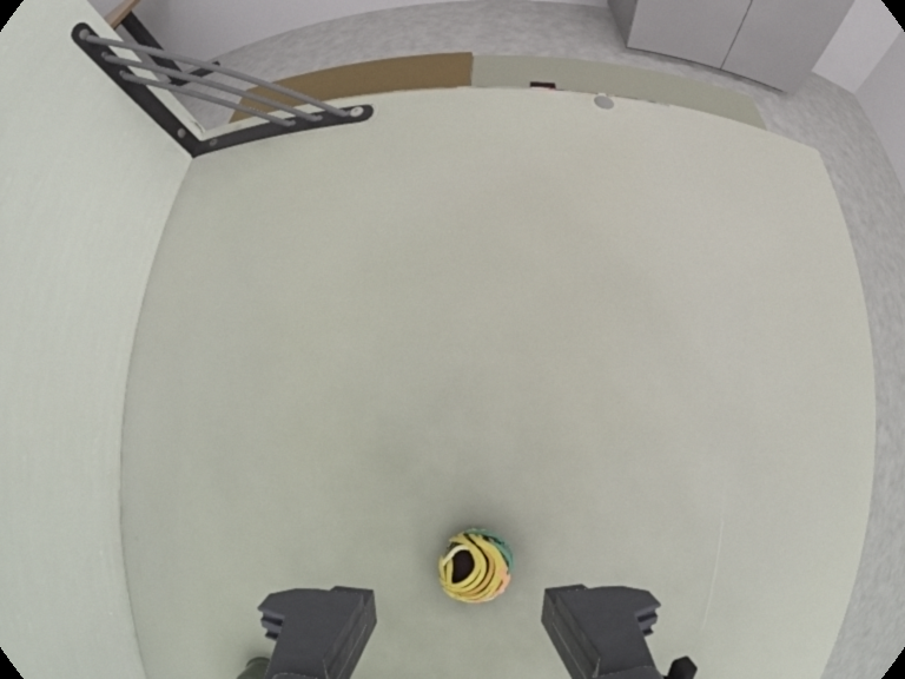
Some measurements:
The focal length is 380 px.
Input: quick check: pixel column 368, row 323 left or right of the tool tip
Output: left
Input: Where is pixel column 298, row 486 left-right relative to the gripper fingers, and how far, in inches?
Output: left by 3.5
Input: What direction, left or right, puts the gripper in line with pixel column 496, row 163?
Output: right
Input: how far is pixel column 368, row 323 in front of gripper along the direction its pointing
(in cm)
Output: 8.1
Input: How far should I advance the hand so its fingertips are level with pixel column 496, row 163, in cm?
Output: 8.9
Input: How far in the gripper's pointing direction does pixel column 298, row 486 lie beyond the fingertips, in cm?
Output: 7.1
